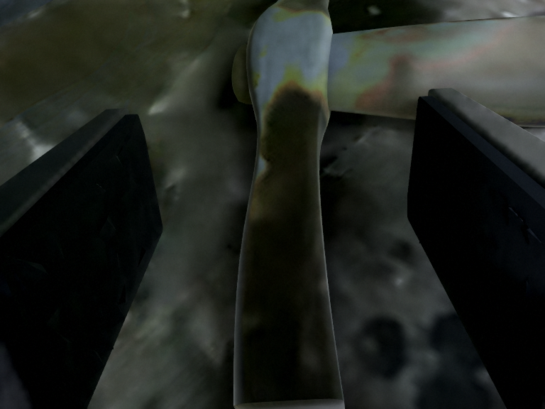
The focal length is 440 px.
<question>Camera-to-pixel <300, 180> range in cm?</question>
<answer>9 centimeters</answer>
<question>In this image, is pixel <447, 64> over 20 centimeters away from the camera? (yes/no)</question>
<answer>No</answer>
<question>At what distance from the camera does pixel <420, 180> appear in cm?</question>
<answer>7 centimeters</answer>
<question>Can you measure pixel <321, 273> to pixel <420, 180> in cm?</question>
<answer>2 centimeters</answer>
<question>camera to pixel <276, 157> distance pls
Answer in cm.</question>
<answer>9 centimeters</answer>
